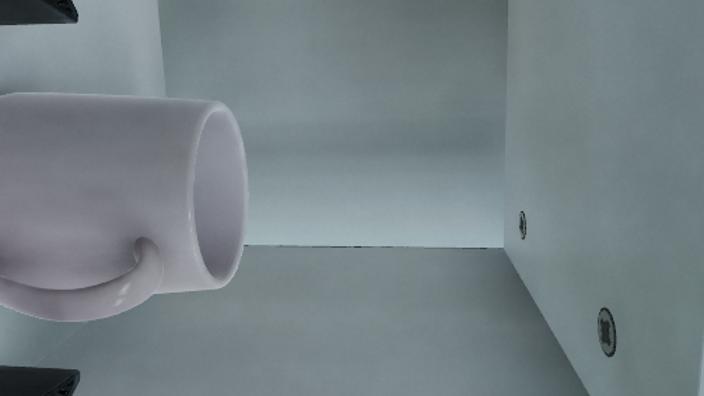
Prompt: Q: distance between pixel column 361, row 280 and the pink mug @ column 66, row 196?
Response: 19.9 centimeters

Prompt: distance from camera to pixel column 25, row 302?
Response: 16.0 centimeters

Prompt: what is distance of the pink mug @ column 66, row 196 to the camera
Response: 17.3 centimeters

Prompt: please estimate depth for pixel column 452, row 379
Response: 23.4 centimeters

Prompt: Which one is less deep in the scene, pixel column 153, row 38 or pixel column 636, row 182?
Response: pixel column 636, row 182

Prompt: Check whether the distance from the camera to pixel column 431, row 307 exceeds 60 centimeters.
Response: no

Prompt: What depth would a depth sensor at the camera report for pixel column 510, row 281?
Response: 33.5 centimeters

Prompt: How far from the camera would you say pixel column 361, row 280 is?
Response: 33.9 centimeters

